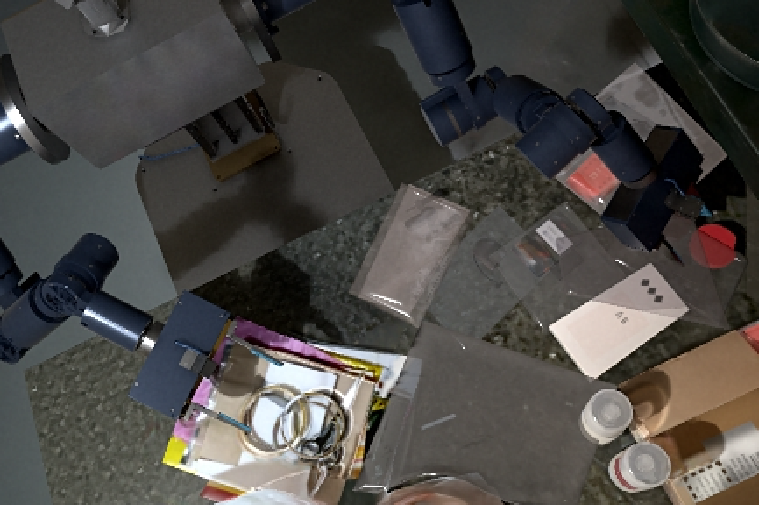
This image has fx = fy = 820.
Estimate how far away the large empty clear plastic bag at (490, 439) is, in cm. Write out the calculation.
Actual size ~ 28.6 cm
Opposite edges: (387, 405), (588, 472)
Size in pixels = sqrt((588 - 387)**2 + (472 - 405)**2) = 212 px
Depth = focal length * actual size / size in pixels = 820 * 28.6 / 212 = 110.6 cm
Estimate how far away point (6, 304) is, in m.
1.373
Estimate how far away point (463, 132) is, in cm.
129.3
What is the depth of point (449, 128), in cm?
128.1
